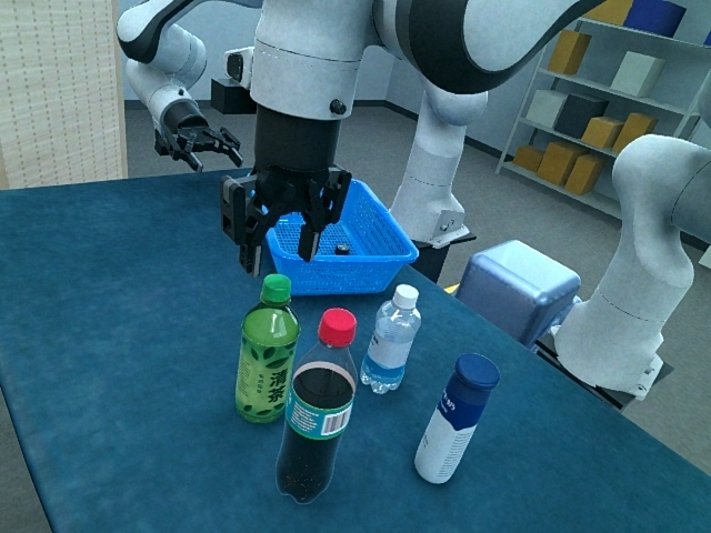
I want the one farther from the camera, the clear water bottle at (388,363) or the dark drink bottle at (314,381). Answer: The clear water bottle.
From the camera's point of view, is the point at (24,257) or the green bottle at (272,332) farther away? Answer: The point at (24,257).
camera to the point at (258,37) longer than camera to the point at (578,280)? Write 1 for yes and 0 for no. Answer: 0
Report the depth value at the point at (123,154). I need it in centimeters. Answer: Roughly 172.1cm.
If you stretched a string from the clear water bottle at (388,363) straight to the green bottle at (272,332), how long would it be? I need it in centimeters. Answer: Roughly 19.6cm.
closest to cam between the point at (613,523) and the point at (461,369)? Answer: The point at (461,369).
